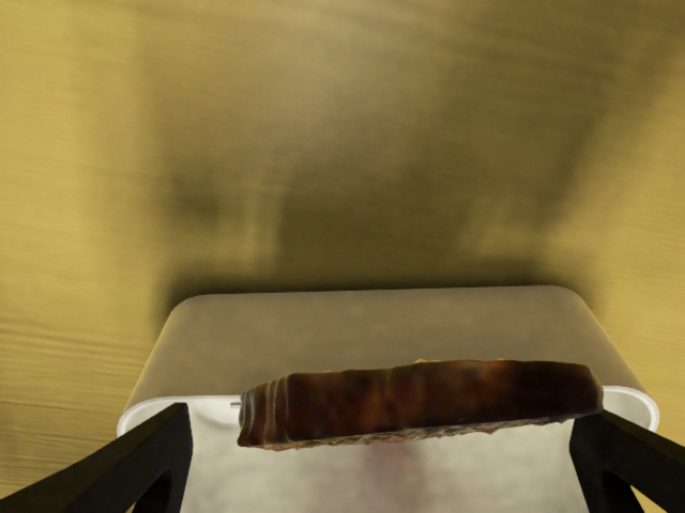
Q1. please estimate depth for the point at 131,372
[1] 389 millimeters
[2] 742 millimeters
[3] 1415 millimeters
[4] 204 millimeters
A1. 4

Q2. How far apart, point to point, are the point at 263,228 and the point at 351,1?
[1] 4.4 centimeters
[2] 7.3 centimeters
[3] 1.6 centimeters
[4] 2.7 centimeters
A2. 2

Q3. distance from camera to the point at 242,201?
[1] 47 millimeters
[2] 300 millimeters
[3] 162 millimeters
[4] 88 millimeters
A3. 3

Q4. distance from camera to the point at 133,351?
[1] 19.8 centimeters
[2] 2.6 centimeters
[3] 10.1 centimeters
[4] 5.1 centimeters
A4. 1

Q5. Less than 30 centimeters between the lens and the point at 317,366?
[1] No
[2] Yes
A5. 2

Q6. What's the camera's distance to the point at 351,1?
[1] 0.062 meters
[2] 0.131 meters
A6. 2

